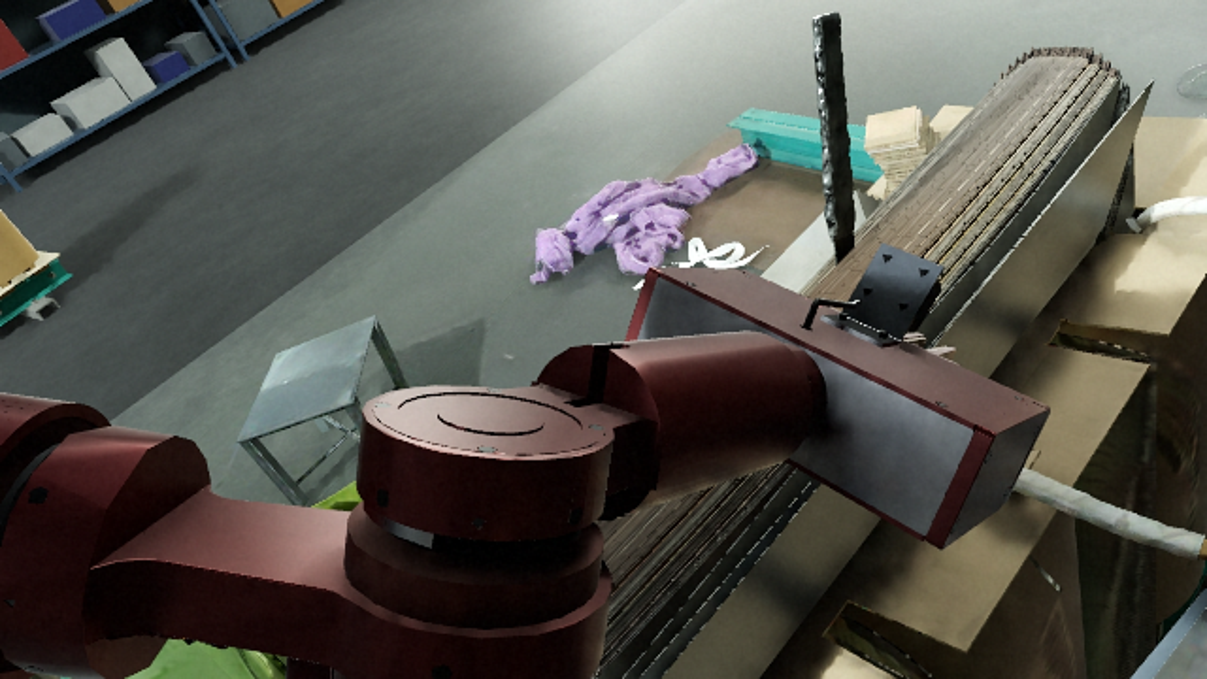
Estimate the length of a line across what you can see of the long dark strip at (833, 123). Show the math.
Physical size ~ 14.6 cm
Edges: (826, 13), (843, 258)
Size in pixels = sqrt((843 - 826)**2 + (258 - 13)**2) = 246 px
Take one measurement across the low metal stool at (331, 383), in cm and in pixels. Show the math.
Physical size ~ 35.9 cm
Edges: (259, 465), (381, 328)
Size in pixels = sqrt((381 - 259)**2 + (465 - 328)**2) = 183 px
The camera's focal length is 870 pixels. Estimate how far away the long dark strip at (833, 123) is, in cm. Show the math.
Depth = focal length * physical size / size in pixels = 870 * 14.6 / 246 = 51.6 cm
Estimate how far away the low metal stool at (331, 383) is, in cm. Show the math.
Depth = focal length * physical size / size in pixels = 870 * 35.9 / 183 = 170.7 cm
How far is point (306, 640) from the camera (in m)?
0.188
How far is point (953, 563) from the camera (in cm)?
47.7
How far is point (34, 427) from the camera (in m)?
0.198
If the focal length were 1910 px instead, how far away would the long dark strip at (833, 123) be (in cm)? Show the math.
Depth = focal length * physical size / size in pixels = 1910 * 14.6 / 246 = 113.4 cm
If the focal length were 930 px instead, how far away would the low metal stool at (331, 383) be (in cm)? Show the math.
Depth = focal length * physical size / size in pixels = 930 * 35.9 / 183 = 182.4 cm
